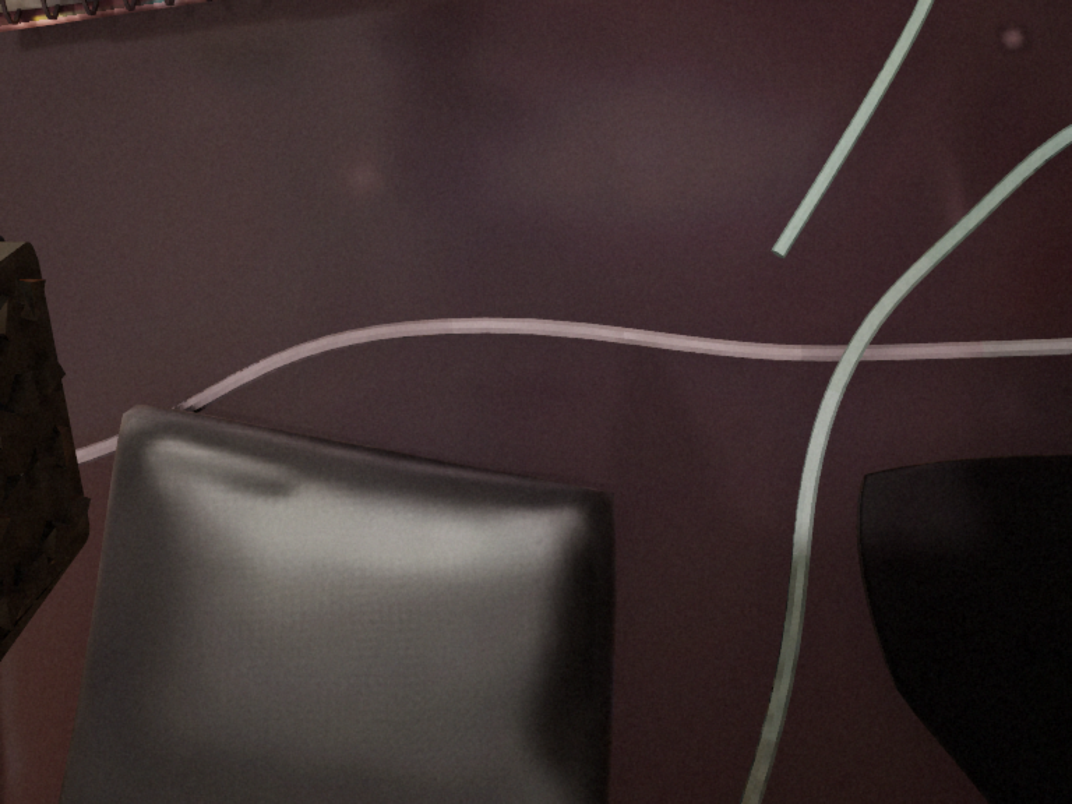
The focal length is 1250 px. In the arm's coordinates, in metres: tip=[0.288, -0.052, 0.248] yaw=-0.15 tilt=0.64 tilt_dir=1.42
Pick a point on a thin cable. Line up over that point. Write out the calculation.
Thin cable: pixel (906, 34)
Going straight down, the gripper lands at: (610, 552)
Offset right in the picture ~ 0.063 m
Offset up in the picture ~ 0.116 m
Picture right, in the arm's axes = (cos(yaw), sin(yaw)) = (cos(-0.15), sin(-0.15)) = (0.989, -0.149)
Picture up, in the arm's axes = (-sin(yaw), cos(yaw)) = (0.149, 0.989)
Move = offset right * picture right + offset up * picture up = 0.063 * (0.989, -0.149) + 0.116 * (0.149, 0.989) = (0.080, 0.105) m
Goal = tip + move = (0.288, -0.052) + (0.080, 0.105) = (0.368, 0.053) m
Distance to move = sqrt(0.080**2 + 0.105**2) = 0.132 m
Already lined up (within 0.02 m)? 0.132 >= 0.02, so no
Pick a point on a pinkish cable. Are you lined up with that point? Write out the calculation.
Pinkish cable: pixel (217, 391)
Going straight down, the gripper lands at: (610, 552)
Offset right in the picture ~ -0.084 m
Offset up in the picture ~ 0.033 m
Picture right, in the arm's axes = (cos(yaw), sin(yaw)) = (cos(-0.15), sin(-0.15)) = (0.989, -0.149)
Picture up, in the arm's axes = (-sin(yaw), cos(yaw)) = (0.149, 0.989)
Move = offset right * picture right + offset up * picture up = -0.084 * (0.989, -0.149) + 0.033 * (0.149, 0.989) = (-0.078, 0.045) m
Goal = tip + move = (0.288, -0.052) + (-0.078, 0.045) = (0.210, -0.007) m
Distance to move = sqrt((-0.078)**2 + 0.045**2) = 0.090 m
Lined up (within 0.02 m)? 0.090 >= 0.02, so no
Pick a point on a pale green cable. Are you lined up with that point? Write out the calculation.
Pale green cable: pixel (986, 210)
Going straight down, the gripper lands at: (610, 552)
Offset right in the picture ~ 0.080 m
Offset up in the picture ~ 0.076 m
Picture right, in the arm's axes = (cos(yaw), sin(yaw)) = (cos(-0.15), sin(-0.15)) = (0.989, -0.149)
Picture up, in the arm's axes = (-sin(yaw), cos(yaw)) = (0.149, 0.989)
Move = offset right * picture right + offset up * picture up = 0.080 * (0.989, -0.149) + 0.076 * (0.149, 0.989) = (0.090, 0.063) m
Goal = tip + move = (0.288, -0.052) + (0.090, 0.063) = (0.378, 0.011) m
Distance to move = sqrt(0.090**2 + 0.063**2) = 0.110 m
Lined up (within 0.02 m)? 0.110 >= 0.02, so no
